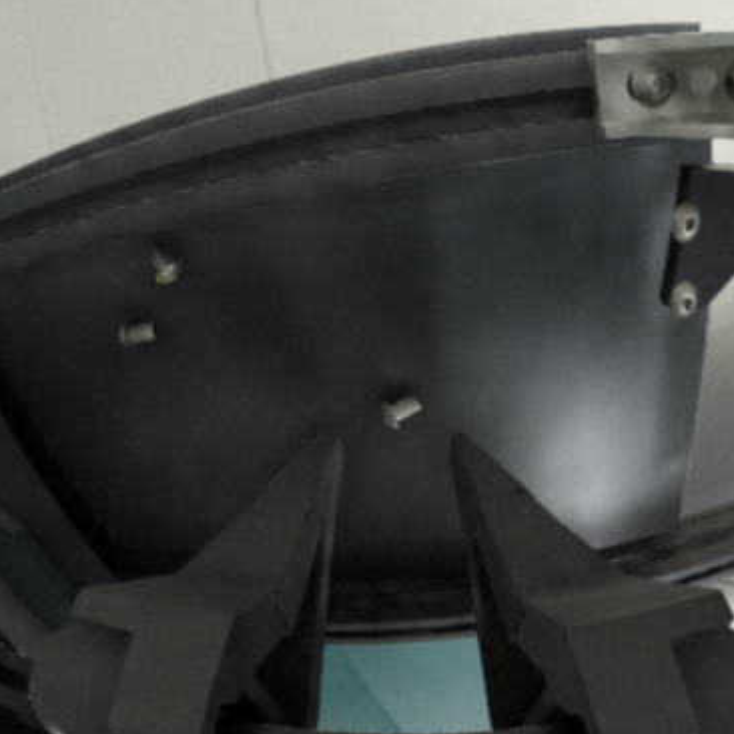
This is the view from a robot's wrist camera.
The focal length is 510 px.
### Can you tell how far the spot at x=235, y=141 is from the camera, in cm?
8.9

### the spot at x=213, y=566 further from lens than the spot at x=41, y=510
No.

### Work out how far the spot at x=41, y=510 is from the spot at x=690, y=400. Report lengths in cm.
22.8

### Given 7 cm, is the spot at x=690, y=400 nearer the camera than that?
No.

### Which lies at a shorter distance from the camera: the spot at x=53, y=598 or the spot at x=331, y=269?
spot at x=331, y=269

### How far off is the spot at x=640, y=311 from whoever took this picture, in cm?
12.1

